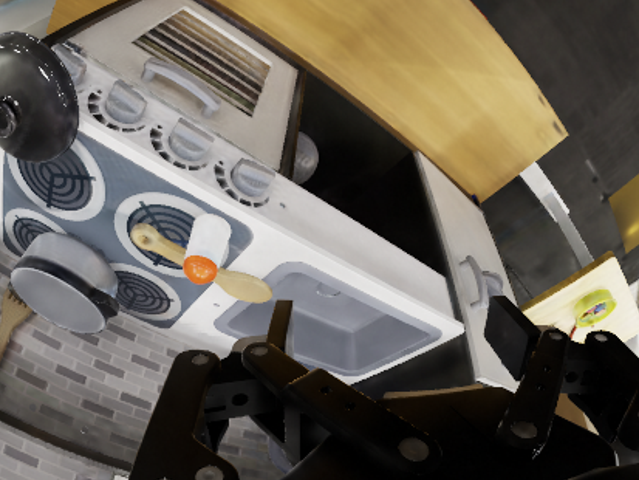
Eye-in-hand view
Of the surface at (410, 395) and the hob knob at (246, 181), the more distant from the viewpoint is the hob knob at (246, 181).
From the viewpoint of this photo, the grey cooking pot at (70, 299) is 391 mm away.
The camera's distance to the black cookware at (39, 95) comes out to 194 mm.
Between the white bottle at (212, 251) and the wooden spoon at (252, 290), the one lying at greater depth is the wooden spoon.
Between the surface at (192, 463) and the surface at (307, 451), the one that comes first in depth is the surface at (192, 463).
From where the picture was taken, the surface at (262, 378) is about 96 mm away.
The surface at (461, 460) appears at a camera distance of 65 mm.
